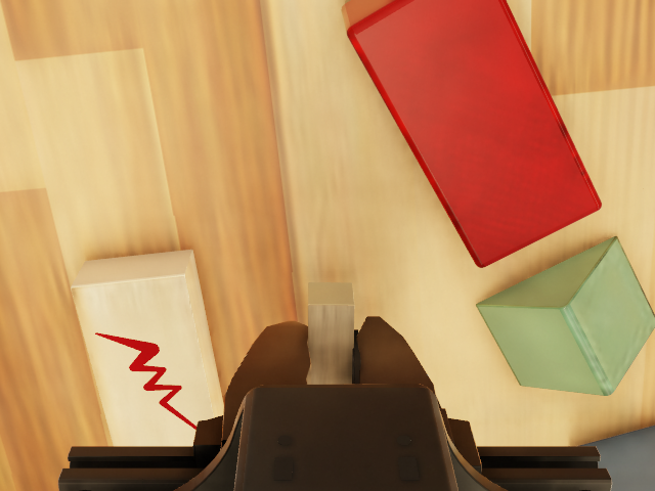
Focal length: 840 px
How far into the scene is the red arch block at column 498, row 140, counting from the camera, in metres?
approximately 0.174 m
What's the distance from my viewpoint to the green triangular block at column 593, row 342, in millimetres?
approximately 207 mm
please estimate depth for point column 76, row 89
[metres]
approximately 0.198 m
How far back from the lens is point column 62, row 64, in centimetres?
approximately 19.6 cm
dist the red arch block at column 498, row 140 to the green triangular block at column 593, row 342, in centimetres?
approximately 6.4 cm
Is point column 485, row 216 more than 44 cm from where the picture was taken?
nope
